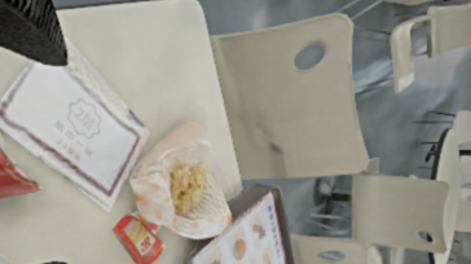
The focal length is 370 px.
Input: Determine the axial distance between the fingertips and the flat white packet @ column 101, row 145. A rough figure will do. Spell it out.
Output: Twenty-five centimetres
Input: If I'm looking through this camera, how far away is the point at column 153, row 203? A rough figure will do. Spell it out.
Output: Forty-seven centimetres
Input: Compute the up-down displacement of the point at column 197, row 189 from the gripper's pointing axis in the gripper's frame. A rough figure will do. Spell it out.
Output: Three centimetres down
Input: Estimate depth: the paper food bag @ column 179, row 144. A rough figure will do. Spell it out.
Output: Fifty centimetres
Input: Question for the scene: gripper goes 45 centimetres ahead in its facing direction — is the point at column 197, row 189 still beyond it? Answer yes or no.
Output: No
